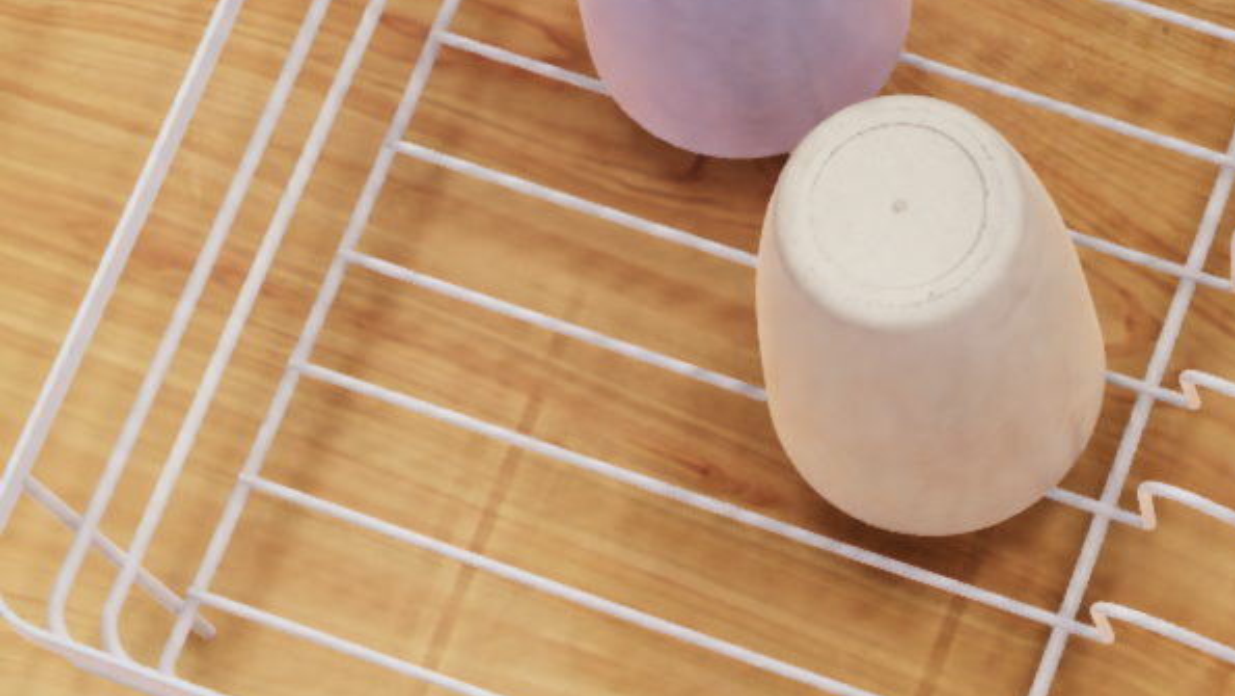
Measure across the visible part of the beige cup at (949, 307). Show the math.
True size ≈ 7.2 cm
Edges: (762, 354), (1083, 274)
Apparent size = √((1083 - 762)² + (354 - 274)²) = 331 px
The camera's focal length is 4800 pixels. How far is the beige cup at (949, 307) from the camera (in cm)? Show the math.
Distance from the camera = focal length · true size / apparent size = 4800 · 7.2 / 331 = 104.4 cm
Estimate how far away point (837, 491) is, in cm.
108.4
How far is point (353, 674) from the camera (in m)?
1.12
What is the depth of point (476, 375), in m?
1.14
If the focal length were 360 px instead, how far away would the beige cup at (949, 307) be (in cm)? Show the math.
Distance from the camera = focal length · true size / apparent size = 360 · 7.2 / 331 = 7.8 cm
